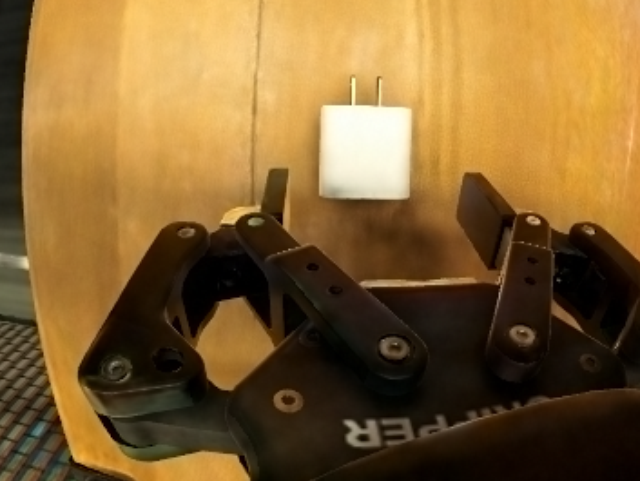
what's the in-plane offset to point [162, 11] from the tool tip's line 4 inches left / 3 inches up
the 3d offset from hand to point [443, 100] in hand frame 2 inches right / 1 inch up / 2 inches forward
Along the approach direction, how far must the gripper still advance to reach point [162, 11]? 3 inches
